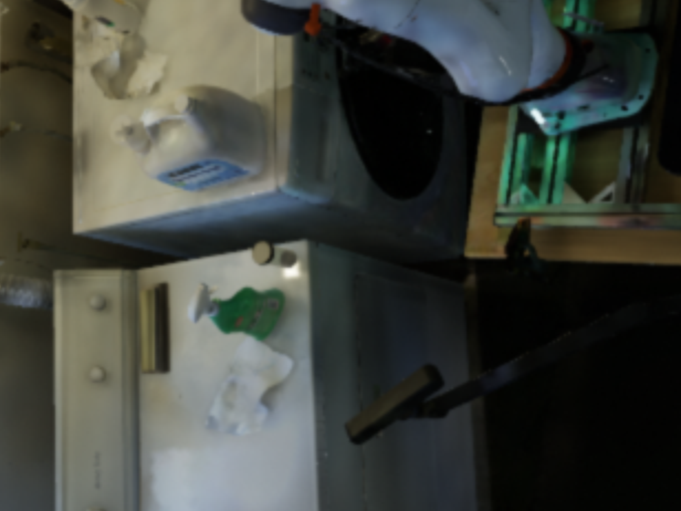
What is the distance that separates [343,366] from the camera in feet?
5.62

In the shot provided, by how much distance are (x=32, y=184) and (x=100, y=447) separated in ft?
2.89

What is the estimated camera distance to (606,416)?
2.23 metres

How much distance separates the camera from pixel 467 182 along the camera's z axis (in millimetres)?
2522

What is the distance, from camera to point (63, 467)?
1.71 meters

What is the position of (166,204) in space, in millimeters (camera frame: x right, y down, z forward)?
(-411, -120, 1748)

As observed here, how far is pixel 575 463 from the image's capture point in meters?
2.24

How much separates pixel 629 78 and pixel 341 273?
2.127 ft

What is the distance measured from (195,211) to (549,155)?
0.73 metres

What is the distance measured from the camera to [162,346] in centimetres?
181.0

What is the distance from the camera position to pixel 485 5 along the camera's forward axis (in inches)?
46.48

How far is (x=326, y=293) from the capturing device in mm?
1688

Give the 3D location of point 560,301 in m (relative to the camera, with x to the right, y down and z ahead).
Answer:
(0.583, 0.142, 2.334)

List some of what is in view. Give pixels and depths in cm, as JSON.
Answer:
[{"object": "crumpled paper towel", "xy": [135, 78], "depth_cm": 185.7}, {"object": "white cloth", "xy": [233, 410], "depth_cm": 168.0}, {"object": "detergent drawer", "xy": [312, 173], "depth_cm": 166.5}, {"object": "white bottle", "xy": [105, 3], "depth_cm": 178.4}, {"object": "white container", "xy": [202, 151], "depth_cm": 149.3}]
